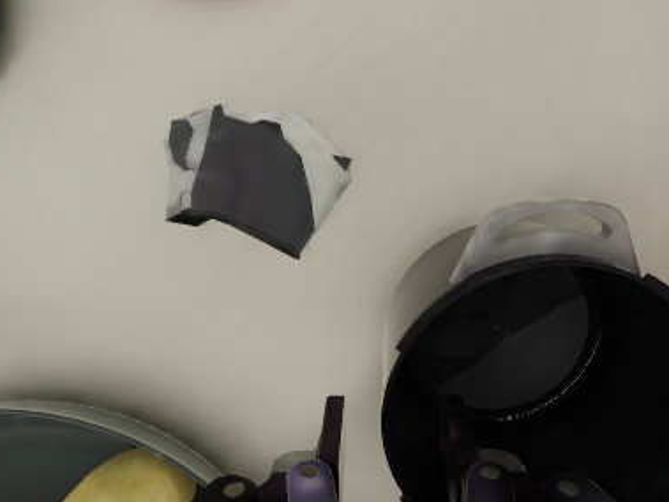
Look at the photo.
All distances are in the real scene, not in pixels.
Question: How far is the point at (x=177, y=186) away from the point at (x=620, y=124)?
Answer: Around 196 mm, point to point.

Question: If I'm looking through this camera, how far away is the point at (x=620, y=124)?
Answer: 227 mm.

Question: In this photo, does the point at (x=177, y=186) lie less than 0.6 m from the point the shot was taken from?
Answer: yes

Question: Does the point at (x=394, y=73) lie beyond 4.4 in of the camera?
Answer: yes

